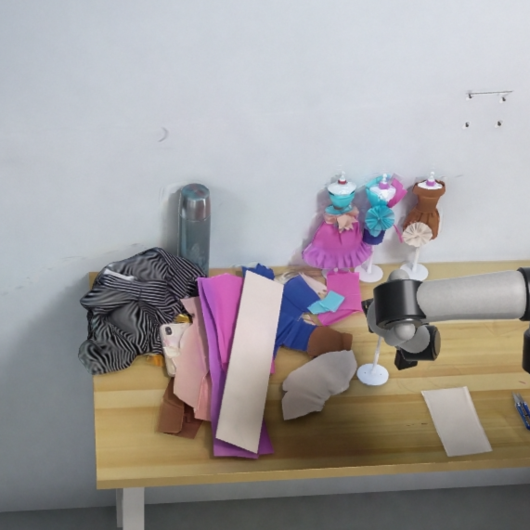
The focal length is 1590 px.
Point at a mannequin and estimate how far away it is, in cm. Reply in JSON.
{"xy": [428, 199], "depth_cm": 331.9}
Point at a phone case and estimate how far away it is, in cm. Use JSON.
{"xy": [171, 332], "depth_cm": 321.2}
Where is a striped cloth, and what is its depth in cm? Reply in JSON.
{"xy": [126, 317], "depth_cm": 319.3}
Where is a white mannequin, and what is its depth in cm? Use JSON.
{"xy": [368, 375], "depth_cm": 318.3}
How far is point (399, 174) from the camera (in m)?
3.332
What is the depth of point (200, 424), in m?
3.040
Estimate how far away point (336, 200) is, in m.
3.284
